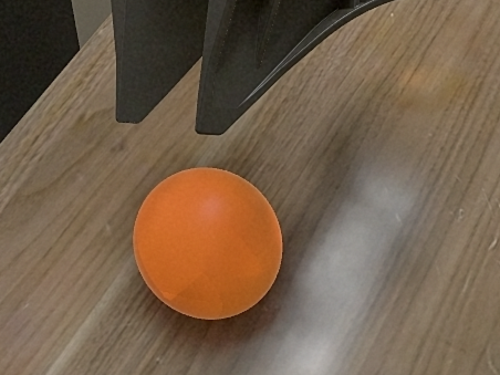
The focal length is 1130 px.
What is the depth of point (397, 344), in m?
0.590
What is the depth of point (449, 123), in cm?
67.3
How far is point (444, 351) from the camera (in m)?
0.587
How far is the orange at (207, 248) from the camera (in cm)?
56.9
